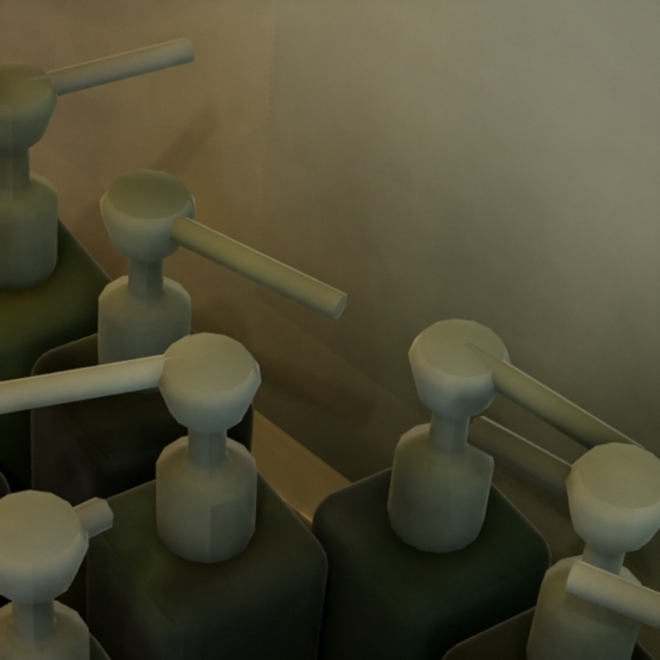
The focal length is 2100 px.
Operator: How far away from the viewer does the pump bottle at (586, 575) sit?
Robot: 436 millimeters
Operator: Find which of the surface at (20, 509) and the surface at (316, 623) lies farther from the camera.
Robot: the surface at (316, 623)
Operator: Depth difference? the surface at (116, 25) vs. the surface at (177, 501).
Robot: 150 millimeters
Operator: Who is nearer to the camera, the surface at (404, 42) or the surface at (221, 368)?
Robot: the surface at (221, 368)
